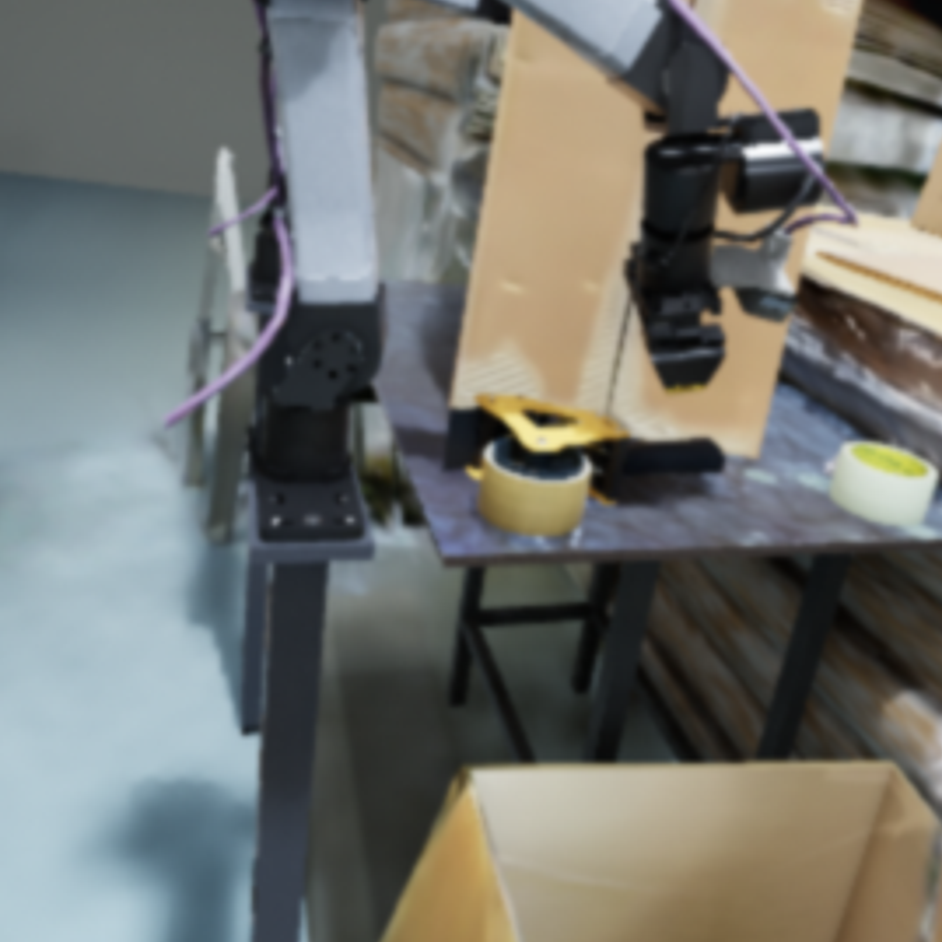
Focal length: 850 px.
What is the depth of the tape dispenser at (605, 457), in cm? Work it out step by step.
Physical span ≈ 23.7 cm
Opposite edges: (448, 427), (703, 476)
Apparent span = √((703 − 448)² + (476 − 427)²) = 260 px
Distance from the camera = focal length × physical span ÷ apparent span = 850 × 23.7 ÷ 260 = 77.5 cm
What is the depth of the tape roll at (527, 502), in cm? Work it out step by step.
Physical span ≈ 8.2 cm
Opposite edges: (480, 486), (584, 501)
Apparent span = √((584 − 480)² + (501 − 486)²) = 105 px
Distance from the camera = focal length × physical span ÷ apparent span = 850 × 8.2 ÷ 105 = 66.4 cm
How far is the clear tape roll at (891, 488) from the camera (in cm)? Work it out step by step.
Physical span ≈ 11.1 cm
Opposite edges: (826, 465), (931, 500)
Apparent span = √((931 − 826)² + (500 − 465)²) = 111 px
Distance from the camera = focal length × physical span ÷ apparent span = 850 × 11.1 ÷ 111 = 85.0 cm
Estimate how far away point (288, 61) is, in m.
0.53
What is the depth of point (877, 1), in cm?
161.4
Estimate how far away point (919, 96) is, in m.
1.70
